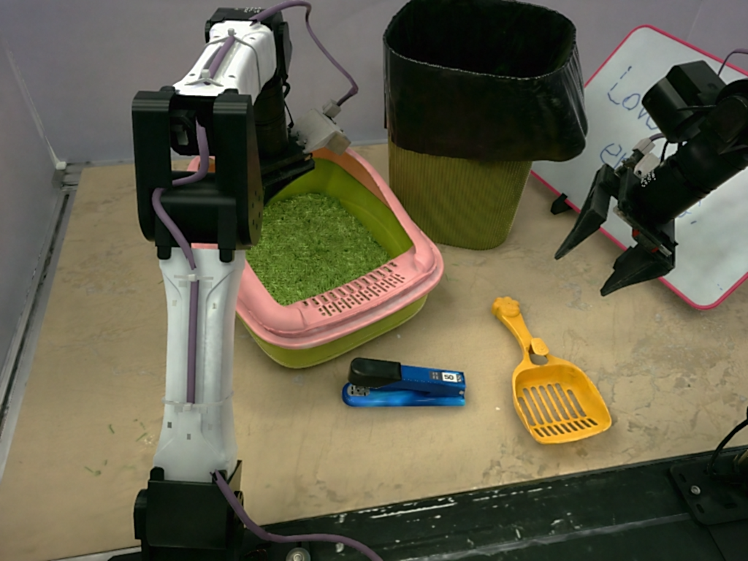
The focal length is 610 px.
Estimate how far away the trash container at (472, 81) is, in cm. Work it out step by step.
True size ~ 25.9 cm
Edge pixels: (383, 81), (583, 81)
Size in pixels = 583 - 383 = 200 px
Distance = focal length * true size / size in pixels = 610 * 25.9 / 200 = 79.0 cm
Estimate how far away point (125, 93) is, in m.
1.052
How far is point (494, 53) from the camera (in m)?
0.935
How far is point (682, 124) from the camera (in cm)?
62.4
